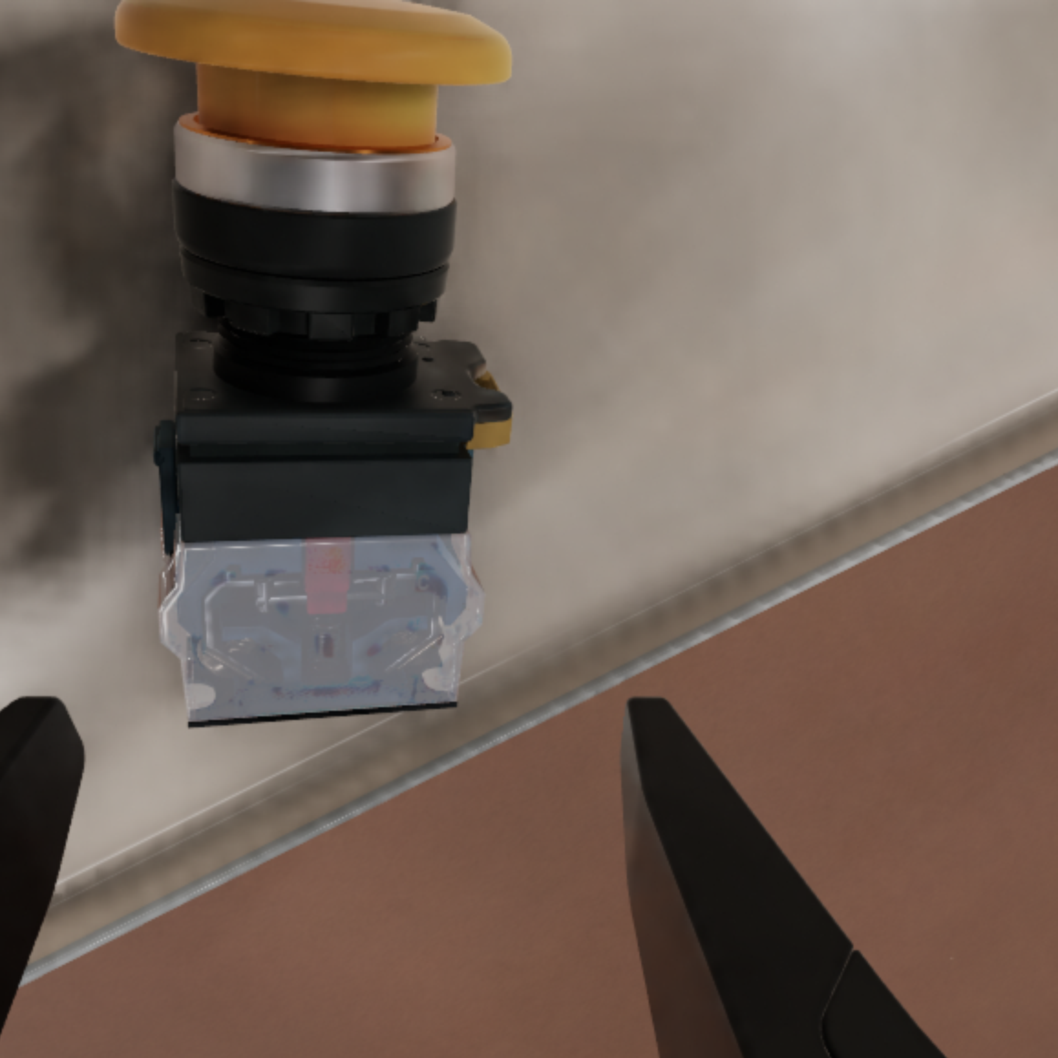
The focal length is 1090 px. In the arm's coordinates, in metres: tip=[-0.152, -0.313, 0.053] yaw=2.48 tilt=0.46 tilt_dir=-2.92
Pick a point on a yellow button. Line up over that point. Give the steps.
Yellow button: at (282, 240)
Where the gripper would land: (321, 635)
Offset right in the image ≈ -0.001 m
Offset up in the image ≈ 0.045 m
Image right, in the arm's axes = (cos(yaw), sin(yaw)) = (cos(2.48), sin(2.48)) = (-0.789, 0.614)
Image up, in the arm's axes = (-sin(yaw), cos(yaw)) = (-0.614, -0.789)
Move = offset right × image right + offset up × image up = -0.001 × (-0.789, 0.614) + 0.045 × (-0.614, -0.789) = (-0.027, -0.036) m
Goal = tip + move = (-0.152, -0.313) + (-0.027, -0.036) = (-0.179, -0.349) m
Length of the move = √((-0.027)² + (-0.036)²) = 0.045 m
Lined up already (within 0.02 m)? 0.045 ≥ 0.02, so no
